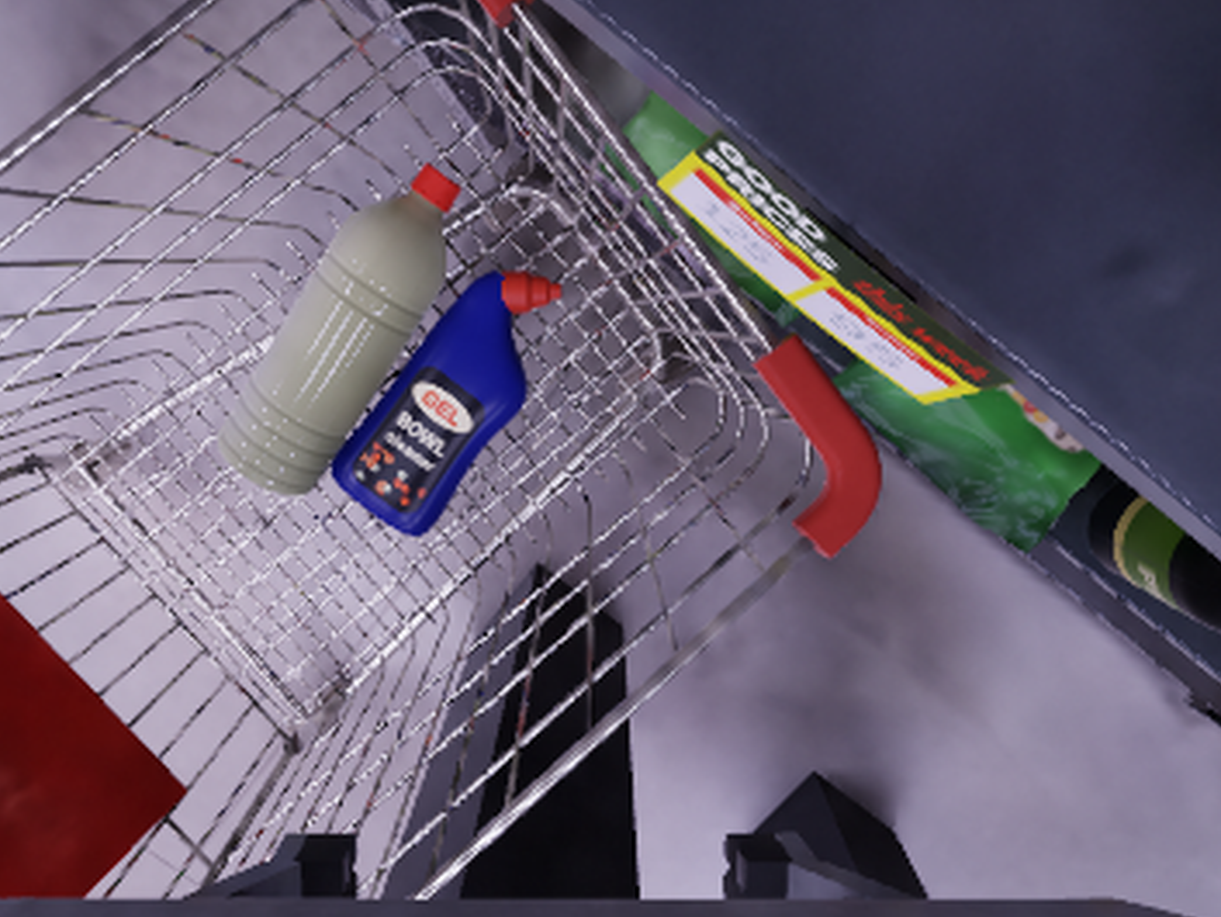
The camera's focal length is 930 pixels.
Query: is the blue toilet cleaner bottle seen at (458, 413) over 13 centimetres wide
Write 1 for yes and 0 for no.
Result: 0
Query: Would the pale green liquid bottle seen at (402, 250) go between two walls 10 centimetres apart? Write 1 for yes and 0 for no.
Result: 1
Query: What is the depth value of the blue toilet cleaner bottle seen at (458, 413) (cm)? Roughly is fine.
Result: 66 centimetres
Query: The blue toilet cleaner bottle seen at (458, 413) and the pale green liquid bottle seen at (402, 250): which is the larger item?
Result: the pale green liquid bottle
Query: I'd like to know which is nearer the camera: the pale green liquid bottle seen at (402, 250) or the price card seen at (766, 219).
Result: the price card
